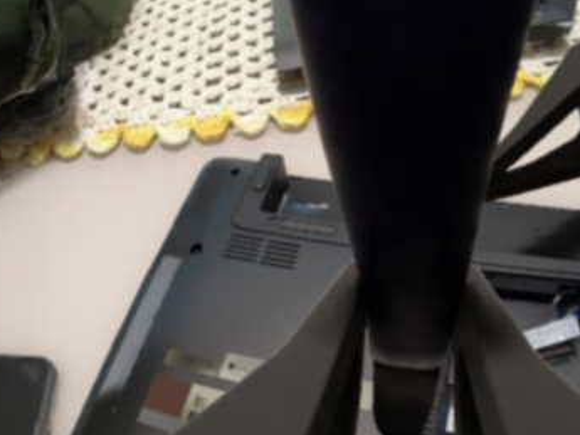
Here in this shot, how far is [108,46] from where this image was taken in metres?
0.470

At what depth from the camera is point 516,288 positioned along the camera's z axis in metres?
0.250

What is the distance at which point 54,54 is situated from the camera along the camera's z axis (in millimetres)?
355

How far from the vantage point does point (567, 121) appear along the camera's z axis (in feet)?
1.140

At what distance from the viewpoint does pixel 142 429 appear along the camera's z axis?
9.24 inches

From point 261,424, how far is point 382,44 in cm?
4.1

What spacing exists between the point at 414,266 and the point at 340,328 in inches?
0.56

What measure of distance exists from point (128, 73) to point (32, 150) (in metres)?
0.097

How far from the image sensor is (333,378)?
75 mm

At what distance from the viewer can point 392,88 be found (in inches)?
2.28

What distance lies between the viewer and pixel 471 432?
0.302 ft

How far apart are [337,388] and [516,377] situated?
2.4 centimetres

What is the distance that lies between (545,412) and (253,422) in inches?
1.24

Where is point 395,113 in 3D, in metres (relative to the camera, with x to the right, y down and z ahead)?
(0.011, -0.011, 0.061)

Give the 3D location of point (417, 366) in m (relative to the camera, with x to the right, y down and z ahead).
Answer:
(0.026, 0.032, 0.124)

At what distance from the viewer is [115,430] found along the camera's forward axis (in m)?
0.237

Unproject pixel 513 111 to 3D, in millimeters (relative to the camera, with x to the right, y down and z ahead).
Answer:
(142, -66, 361)
